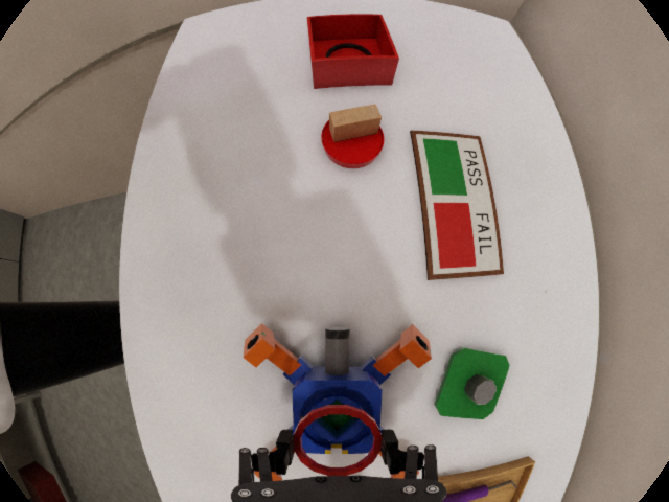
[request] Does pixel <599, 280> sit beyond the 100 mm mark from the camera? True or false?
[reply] True.
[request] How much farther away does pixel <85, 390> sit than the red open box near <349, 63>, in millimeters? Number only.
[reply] 653
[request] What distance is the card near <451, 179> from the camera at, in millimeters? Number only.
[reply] 252
